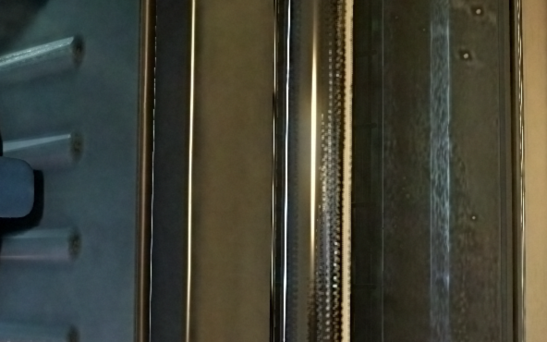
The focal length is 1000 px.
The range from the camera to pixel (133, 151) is 276 millimeters.
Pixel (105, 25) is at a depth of 290 millimeters.
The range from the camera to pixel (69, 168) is 299 millimeters.
